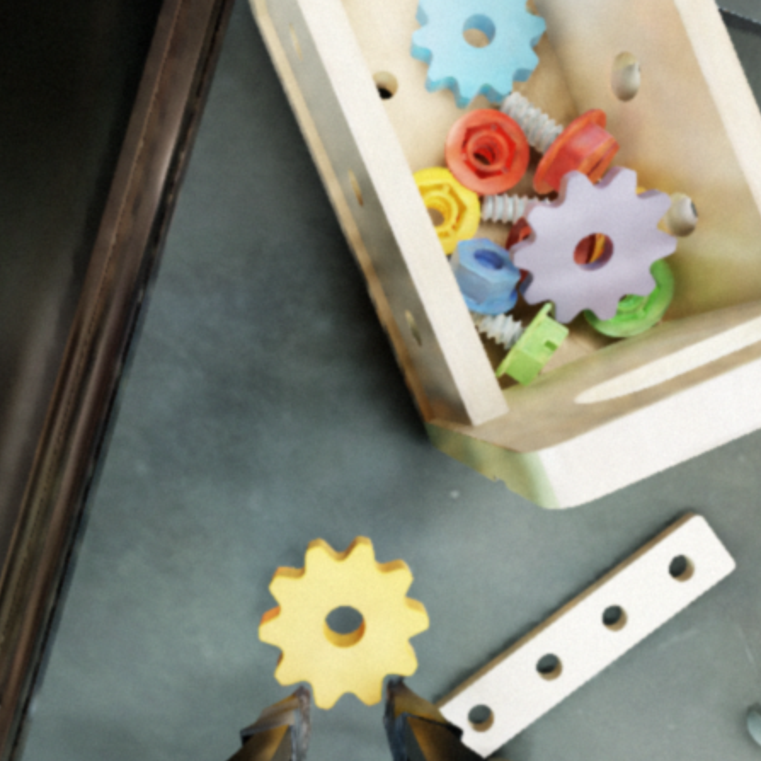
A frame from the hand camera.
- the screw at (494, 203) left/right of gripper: right
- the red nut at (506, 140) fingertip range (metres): 0.22
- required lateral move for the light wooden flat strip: right
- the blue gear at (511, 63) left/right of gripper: right
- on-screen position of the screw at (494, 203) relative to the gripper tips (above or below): above
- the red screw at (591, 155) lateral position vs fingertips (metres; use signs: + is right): +0.09
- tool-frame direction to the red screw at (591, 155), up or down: up
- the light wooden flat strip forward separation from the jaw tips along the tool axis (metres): 0.05
